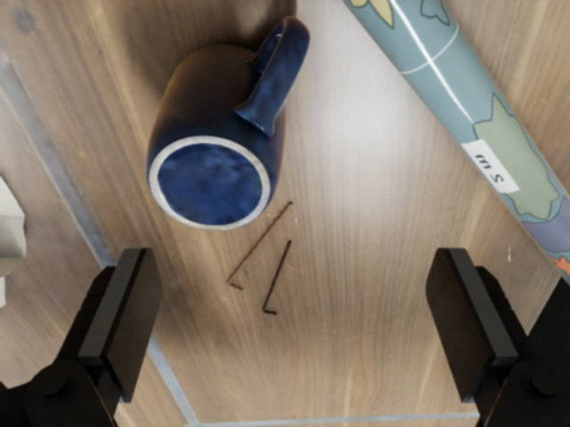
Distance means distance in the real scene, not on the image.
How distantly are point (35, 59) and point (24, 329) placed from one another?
343 millimetres

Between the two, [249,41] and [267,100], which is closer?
[267,100]

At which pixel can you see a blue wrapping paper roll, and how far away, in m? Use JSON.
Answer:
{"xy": [468, 108], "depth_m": 0.261}

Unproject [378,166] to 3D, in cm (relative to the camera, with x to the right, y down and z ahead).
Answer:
(7.7, -3.9, 33.5)

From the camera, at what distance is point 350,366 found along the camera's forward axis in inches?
21.31

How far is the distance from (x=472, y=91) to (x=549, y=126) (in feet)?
0.350

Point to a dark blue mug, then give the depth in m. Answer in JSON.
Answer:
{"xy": [230, 102], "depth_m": 0.213}

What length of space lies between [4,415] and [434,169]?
322mm

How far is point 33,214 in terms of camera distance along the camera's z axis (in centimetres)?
36.3

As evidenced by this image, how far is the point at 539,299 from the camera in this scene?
1.489 ft

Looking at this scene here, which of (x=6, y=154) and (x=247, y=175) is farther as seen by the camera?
(x=6, y=154)

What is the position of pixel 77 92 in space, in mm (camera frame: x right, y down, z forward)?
(-149, -86, 290)

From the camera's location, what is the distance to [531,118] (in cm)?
30.9

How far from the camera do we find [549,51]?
27.6 cm

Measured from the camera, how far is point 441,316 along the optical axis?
118 mm

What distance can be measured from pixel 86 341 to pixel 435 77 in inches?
9.29

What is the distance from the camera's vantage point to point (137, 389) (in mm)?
573

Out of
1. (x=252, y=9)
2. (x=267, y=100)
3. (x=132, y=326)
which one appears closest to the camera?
(x=132, y=326)

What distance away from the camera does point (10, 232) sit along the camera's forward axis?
0.357m
